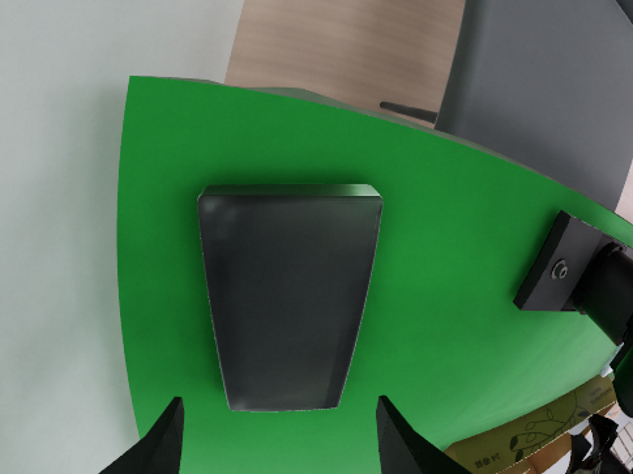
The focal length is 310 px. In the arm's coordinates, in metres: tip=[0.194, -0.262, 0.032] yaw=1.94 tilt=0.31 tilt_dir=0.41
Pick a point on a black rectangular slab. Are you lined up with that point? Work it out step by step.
Black rectangular slab: at (272, 261)
Spot straight below the gripper: (278, 350)
Offset right in the image ≈ -0.004 m
Offset up in the image ≈ 0.059 m
Image right, in the arm's axes = (cos(yaw), sin(yaw)) = (cos(1.94), sin(1.94)) = (-0.361, 0.933)
Image up, in the arm's axes = (-sin(yaw), cos(yaw)) = (-0.933, -0.361)
Move = offset right * image right + offset up * image up = -0.004 * (-0.361, 0.933) + 0.059 * (-0.933, -0.361) = (-0.054, -0.025) m
Target = tip + move = (0.194, -0.262) + (-0.054, -0.025) = (0.140, -0.287) m
Distance to move = sqrt((-0.054)^2 + (-0.025)^2) = 0.060 m
Lined up (within 0.02 m)? 0.060 >= 0.02, so no
